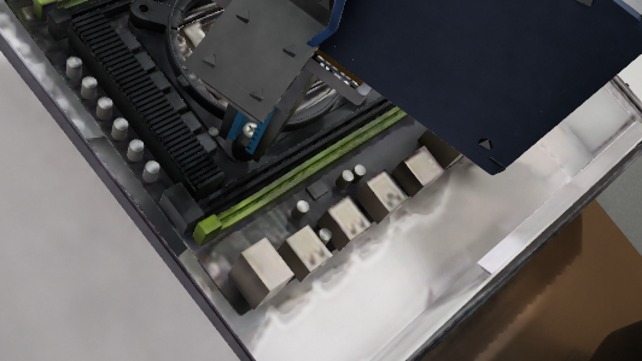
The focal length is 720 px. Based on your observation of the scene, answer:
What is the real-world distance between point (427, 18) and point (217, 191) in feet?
0.499

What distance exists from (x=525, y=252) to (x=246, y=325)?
5.19 inches

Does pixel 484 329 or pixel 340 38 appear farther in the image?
pixel 484 329

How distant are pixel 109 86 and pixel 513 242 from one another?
0.623 feet

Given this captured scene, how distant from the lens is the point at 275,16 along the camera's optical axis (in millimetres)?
207

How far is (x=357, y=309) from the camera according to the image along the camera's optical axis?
32.2 cm

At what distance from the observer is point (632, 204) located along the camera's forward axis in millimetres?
1158

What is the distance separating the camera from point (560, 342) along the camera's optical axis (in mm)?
375

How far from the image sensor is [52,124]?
261 millimetres

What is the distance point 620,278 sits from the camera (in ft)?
1.336

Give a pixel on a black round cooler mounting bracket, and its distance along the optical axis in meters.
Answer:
(155, 18), 0.334 meters

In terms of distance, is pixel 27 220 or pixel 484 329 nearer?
pixel 27 220

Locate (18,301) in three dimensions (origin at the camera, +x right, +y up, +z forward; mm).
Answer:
(-78, -31, 188)

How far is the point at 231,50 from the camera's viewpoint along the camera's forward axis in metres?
0.204

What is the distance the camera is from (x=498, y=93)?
7.69 inches

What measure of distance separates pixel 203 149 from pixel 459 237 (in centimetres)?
13.5

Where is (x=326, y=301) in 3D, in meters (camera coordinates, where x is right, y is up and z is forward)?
(0.002, -0.054, 0.319)

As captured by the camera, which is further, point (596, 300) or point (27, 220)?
point (596, 300)
